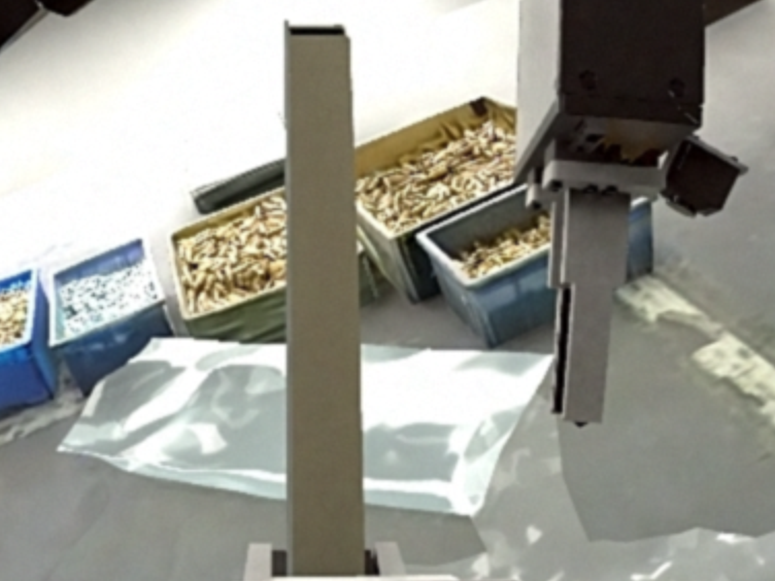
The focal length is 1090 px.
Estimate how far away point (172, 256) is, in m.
0.882
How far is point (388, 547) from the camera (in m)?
0.199
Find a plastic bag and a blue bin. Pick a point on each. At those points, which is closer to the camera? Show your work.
Plastic bag: at (182, 390), depth ≈ 71.3 cm
Blue bin: at (104, 349), depth ≈ 80.1 cm
Depths: 71.3 < 80.1
Closer to the camera: plastic bag
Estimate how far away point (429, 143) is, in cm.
91.9
